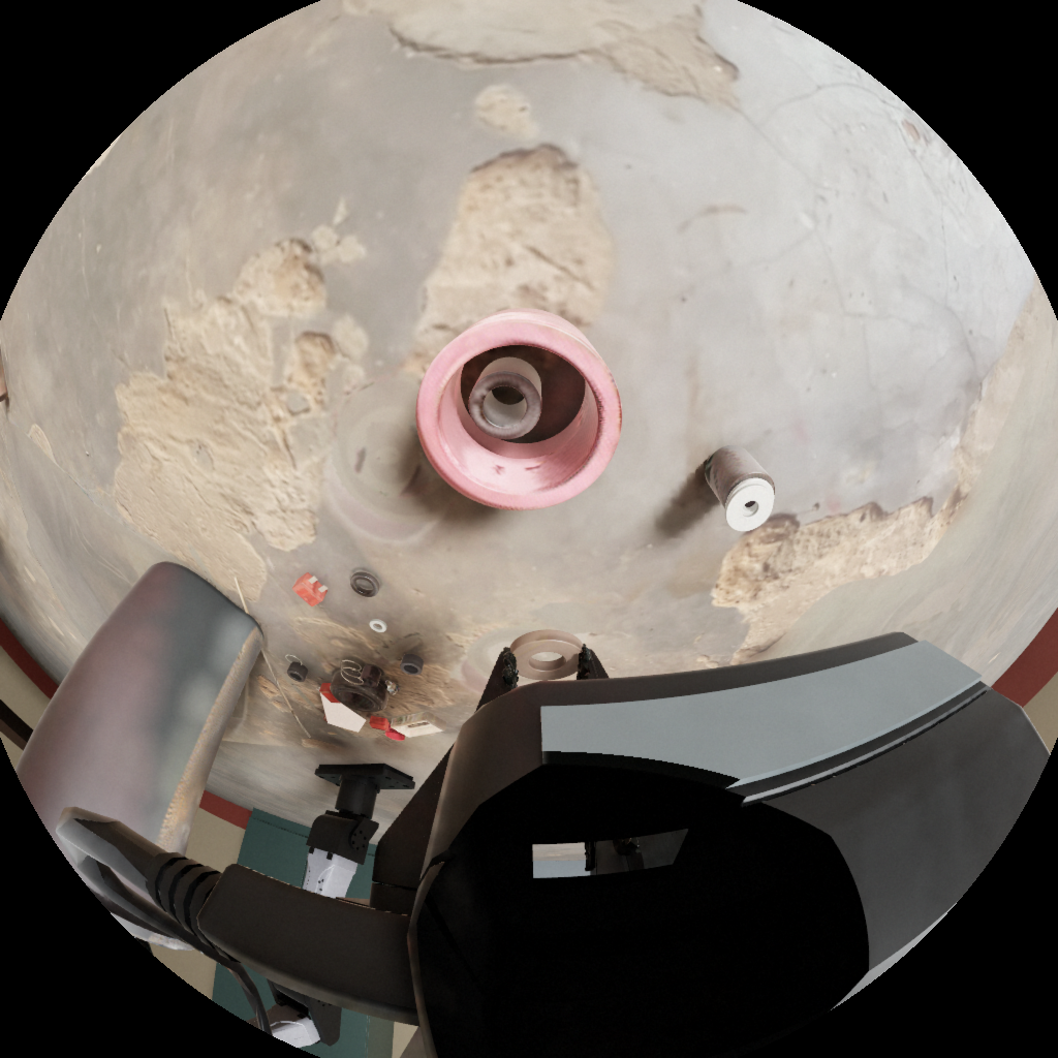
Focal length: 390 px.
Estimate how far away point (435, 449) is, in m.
0.132
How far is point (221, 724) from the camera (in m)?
0.206
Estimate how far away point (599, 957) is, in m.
0.026
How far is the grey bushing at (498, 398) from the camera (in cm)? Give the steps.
Physical size: about 2.7 cm
Edge pixels: (469, 398), (541, 398)
Apparent size = 541 - 469 = 72 px
Distance from the camera = focal length * physical size / apparent size = 390 * 2.7 / 72 = 14.6 cm
